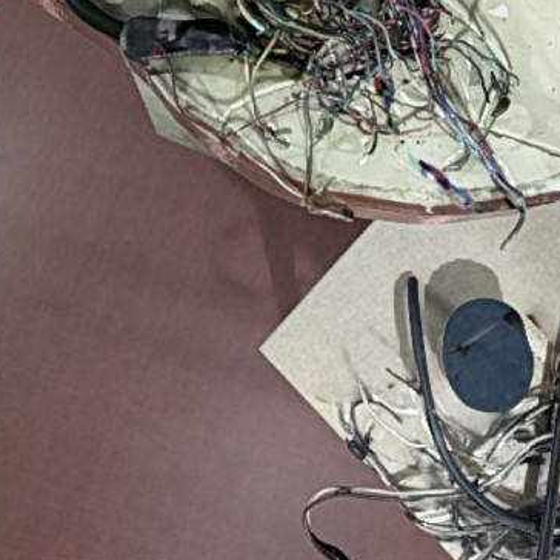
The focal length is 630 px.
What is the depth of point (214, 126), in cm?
45.0
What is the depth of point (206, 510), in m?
1.422
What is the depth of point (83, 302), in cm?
149.4
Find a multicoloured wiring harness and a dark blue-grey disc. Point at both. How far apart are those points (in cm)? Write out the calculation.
Multicoloured wiring harness: at (417, 13), depth ≈ 42.4 cm
Dark blue-grey disc: at (496, 333), depth ≈ 66.9 cm
Gap across the image ≈ 30.2 cm
Depth gap = 66.9 - 42.4 = 24.5 cm
Straight-line distance = sqrt(gap across the image^2 + depth gap^2) = sqrt(30.2^2 + 24.5^2) = 38.9 cm
